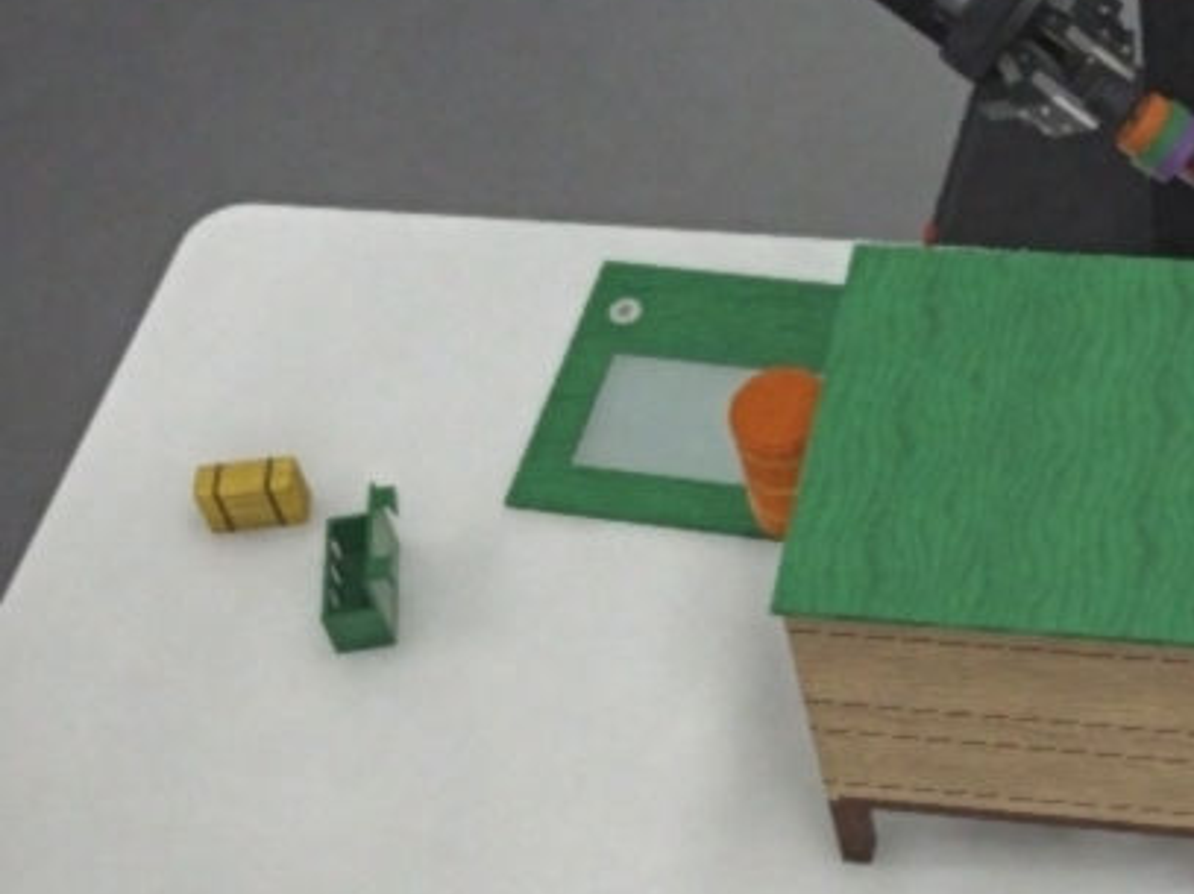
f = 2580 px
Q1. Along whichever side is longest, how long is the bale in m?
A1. 0.06

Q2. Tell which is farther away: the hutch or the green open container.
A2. green open container

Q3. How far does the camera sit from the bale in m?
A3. 1.33

